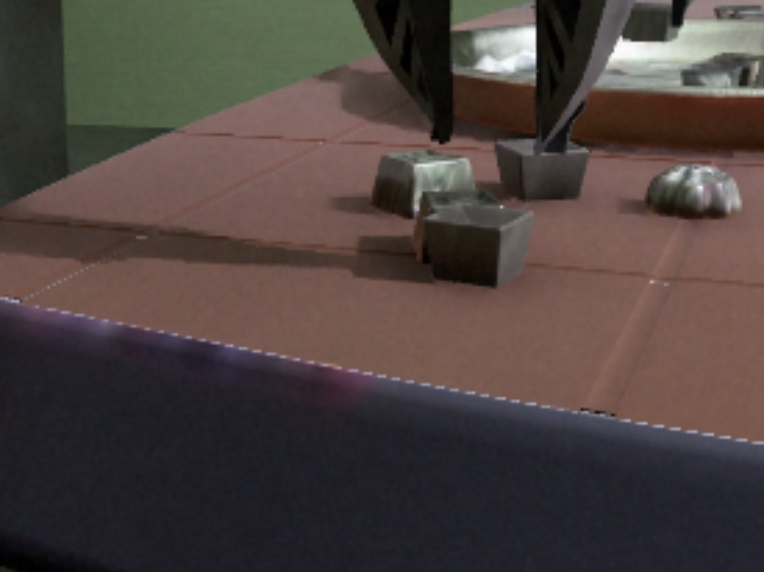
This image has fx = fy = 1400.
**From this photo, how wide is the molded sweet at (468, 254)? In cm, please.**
The physical width of the molded sweet at (468, 254) comes out to 2.6 cm.

